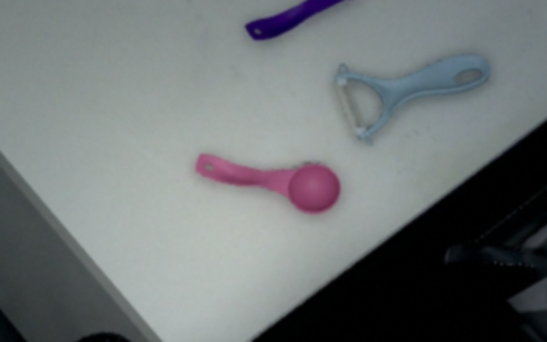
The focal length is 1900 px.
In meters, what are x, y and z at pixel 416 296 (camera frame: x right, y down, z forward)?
(0.110, 0.096, 1.455)

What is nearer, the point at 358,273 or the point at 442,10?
the point at 358,273

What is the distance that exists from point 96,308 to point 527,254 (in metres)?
0.458

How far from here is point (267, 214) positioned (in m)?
1.490

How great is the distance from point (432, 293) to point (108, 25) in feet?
1.148

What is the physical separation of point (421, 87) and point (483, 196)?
0.349 ft

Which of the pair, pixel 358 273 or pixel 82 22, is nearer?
pixel 358 273

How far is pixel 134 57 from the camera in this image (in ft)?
5.080

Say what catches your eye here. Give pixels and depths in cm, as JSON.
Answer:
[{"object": "pale blue peeler", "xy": [418, 88], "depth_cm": 153.2}, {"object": "purple measuring spoon", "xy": [304, 11], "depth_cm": 156.3}, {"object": "pink measuring spoon", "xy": [322, 191], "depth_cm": 149.5}, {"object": "burner grate", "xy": [470, 285], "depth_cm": 142.7}]

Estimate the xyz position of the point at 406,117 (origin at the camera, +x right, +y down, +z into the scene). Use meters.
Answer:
(0.106, -0.043, 1.529)

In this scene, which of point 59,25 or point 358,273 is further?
point 59,25

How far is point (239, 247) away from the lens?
1.477 m

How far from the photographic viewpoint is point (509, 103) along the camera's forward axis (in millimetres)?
1535

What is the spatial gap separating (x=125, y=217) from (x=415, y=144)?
0.782ft

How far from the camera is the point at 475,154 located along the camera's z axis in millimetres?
1515

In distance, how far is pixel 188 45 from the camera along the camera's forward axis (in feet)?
5.099

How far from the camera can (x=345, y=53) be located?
1.553 m

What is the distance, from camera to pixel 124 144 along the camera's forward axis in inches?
59.62
